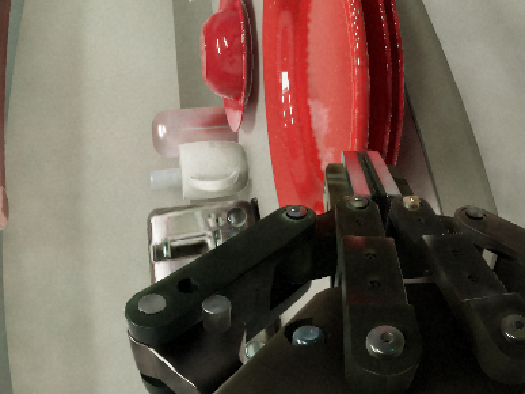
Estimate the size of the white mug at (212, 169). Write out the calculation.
Actual span ≈ 11.2 cm
Edges: (180, 172), (248, 166)
Span in pixels = sqrt((248 - 180)^2 + (172 - 166)^2) = 68 px
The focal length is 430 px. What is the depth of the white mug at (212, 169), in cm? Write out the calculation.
Depth = focal length * actual span / span in pixels = 430 * 11.2 / 68 = 70.8 cm
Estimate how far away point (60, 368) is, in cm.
69.5
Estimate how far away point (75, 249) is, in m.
0.79
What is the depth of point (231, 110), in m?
0.75
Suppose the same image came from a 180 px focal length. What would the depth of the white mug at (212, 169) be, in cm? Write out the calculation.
Depth = focal length * actual span / span in pixels = 180 * 11.2 / 68 = 29.6 cm
